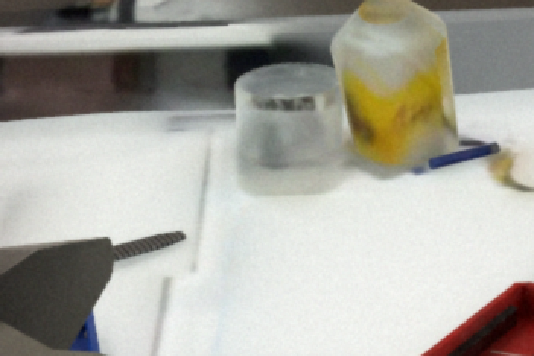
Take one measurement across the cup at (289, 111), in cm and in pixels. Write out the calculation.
Real size ≈ 6.7 cm
Opposite edges: (235, 114), (343, 110)
Apparent size = √((343 − 235)² + (114 − 110)²) = 108 px
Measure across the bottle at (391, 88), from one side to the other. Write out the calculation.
Real size ≈ 6.6 cm
Opposite edges: (342, 94), (451, 82)
Apparent size = √((451 − 342)² + (94 − 82)²) = 110 px
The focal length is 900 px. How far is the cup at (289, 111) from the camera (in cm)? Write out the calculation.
Depth = focal length × real size / apparent size = 900 × 6.7 / 108 = 55.8 cm
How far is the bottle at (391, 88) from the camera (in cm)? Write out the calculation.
Depth = focal length × real size / apparent size = 900 × 6.6 / 110 = 54.0 cm
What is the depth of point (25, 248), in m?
0.130
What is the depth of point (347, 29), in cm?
52.4
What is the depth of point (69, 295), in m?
0.140
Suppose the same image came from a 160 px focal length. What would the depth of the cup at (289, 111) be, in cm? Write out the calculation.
Depth = focal length × real size / apparent size = 160 × 6.7 / 108 = 9.9 cm
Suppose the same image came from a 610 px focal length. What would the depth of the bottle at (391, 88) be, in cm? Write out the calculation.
Depth = focal length × real size / apparent size = 610 × 6.6 / 110 = 36.6 cm
